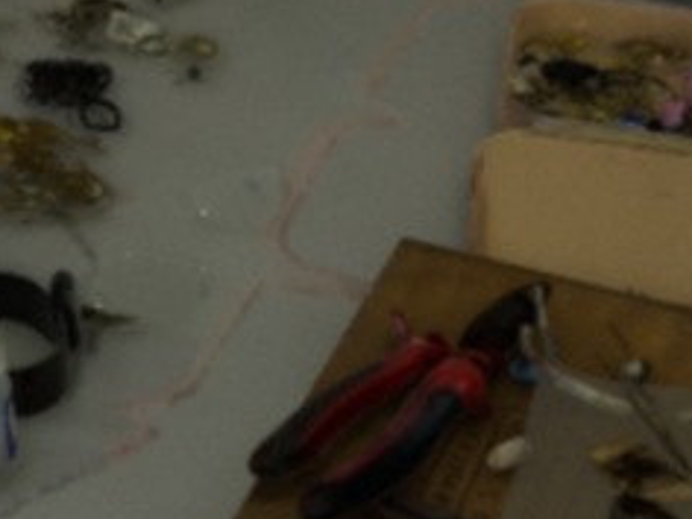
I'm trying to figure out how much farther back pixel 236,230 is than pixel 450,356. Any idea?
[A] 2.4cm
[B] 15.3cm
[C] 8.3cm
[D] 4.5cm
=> B
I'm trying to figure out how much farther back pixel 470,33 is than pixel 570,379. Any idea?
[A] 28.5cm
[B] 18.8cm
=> A
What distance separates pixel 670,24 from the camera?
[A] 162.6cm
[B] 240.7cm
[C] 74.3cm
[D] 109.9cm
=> D
